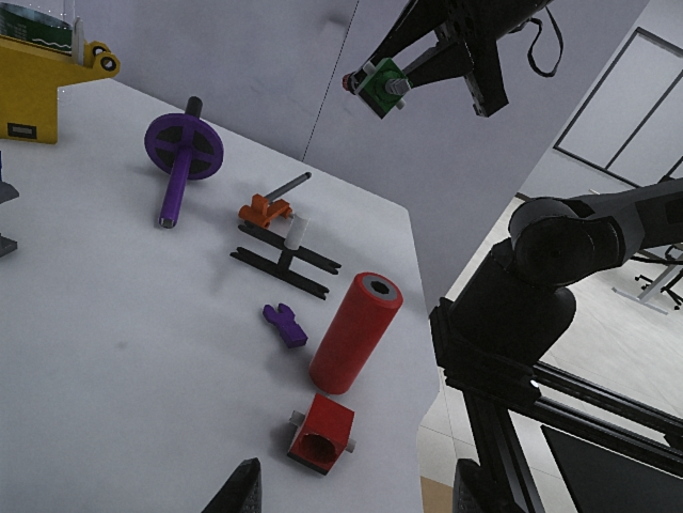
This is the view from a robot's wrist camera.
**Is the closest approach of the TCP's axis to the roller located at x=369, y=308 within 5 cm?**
yes

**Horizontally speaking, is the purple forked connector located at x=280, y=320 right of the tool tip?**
no

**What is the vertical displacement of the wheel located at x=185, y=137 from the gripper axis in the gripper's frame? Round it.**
15 cm up

